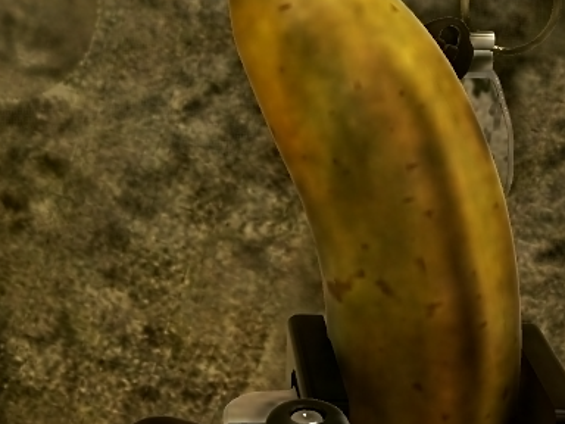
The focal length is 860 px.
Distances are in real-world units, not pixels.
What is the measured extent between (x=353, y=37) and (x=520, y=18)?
0.376 ft

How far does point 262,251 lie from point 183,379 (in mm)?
45

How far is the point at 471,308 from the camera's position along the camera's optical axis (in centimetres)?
14.0

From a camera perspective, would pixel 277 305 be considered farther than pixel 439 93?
Yes

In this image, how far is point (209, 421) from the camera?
253mm

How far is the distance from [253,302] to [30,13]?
0.328ft

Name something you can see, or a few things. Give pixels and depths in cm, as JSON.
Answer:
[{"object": "banana", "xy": [412, 368], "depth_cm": 14.0}]

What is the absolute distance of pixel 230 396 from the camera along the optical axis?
0.25 m

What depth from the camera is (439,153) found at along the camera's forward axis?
0.451 feet

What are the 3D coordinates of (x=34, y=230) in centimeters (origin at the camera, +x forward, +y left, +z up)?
(24.1, 7.0, -0.5)

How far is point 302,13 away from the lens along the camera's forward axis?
13.6 cm

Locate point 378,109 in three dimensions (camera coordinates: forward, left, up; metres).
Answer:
(0.135, -0.015, 0.016)

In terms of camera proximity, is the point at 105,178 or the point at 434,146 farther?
the point at 105,178

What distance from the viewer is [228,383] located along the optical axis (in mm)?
251

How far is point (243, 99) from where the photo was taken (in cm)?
23.6

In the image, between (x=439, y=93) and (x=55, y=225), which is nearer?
(x=439, y=93)

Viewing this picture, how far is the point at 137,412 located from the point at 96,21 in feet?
0.37

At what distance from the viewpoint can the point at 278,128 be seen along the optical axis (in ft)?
0.47
